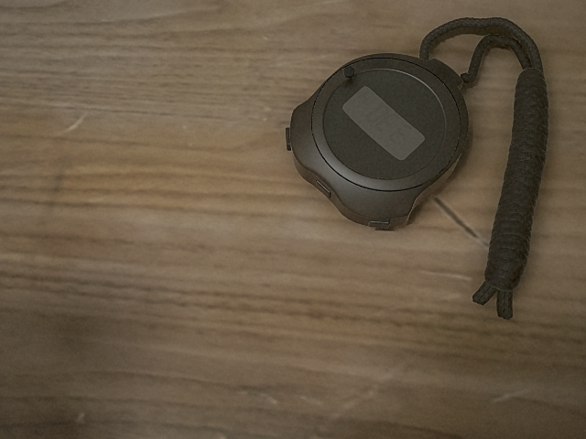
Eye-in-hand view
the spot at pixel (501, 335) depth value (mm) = 244
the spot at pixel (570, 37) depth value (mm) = 284
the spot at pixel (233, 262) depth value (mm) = 263
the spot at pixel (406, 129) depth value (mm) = 256
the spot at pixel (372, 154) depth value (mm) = 253
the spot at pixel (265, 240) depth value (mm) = 265
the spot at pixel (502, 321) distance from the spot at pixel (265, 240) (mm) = 92
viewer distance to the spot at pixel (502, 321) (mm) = 246
